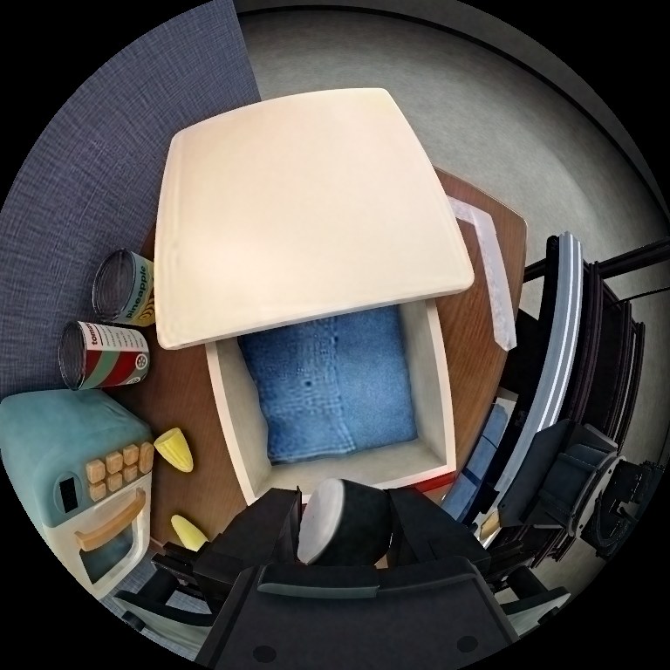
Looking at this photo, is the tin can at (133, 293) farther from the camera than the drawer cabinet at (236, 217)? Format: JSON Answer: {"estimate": true}
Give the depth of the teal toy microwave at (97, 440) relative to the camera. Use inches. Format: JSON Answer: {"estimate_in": 4.3}
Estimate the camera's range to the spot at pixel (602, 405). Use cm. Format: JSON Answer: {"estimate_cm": 22.6}
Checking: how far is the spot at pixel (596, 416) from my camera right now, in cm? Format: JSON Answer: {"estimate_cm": 22.6}
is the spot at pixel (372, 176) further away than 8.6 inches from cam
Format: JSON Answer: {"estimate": false}
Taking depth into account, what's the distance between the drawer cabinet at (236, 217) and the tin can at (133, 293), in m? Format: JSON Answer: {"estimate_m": 0.128}
